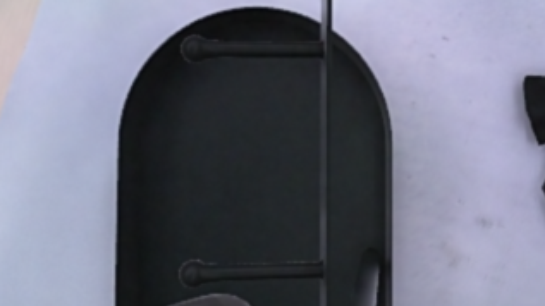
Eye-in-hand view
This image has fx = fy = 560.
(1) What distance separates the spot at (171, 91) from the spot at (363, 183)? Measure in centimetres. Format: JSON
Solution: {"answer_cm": 13.3}
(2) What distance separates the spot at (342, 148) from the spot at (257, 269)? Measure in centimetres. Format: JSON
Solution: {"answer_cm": 19.0}
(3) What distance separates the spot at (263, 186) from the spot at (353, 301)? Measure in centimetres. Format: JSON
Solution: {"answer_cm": 13.4}
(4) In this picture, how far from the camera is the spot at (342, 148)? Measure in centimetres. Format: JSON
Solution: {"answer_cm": 34.8}
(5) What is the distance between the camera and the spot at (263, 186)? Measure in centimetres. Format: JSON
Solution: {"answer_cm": 35.5}
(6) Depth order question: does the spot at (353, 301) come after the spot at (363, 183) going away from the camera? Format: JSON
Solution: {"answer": false}
